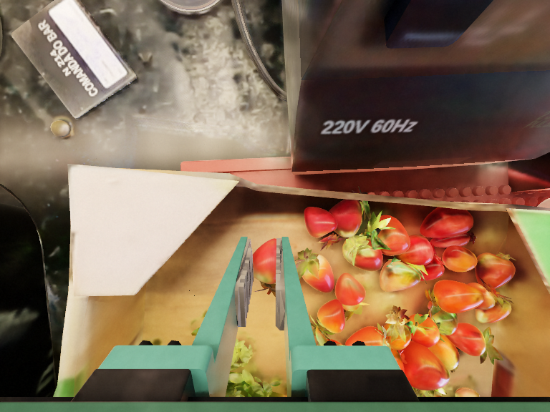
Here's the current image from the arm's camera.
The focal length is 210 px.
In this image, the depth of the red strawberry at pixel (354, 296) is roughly 16.5 centimetres.
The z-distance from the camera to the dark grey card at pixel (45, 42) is 18.1 centimetres.
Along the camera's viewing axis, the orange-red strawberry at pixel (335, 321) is 16.5 centimetres out.
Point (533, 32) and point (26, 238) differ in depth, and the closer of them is point (533, 32).
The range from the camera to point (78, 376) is 11.8 centimetres.
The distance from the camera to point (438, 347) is 17.6 centimetres.
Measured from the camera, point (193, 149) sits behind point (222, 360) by 12.3 centimetres.
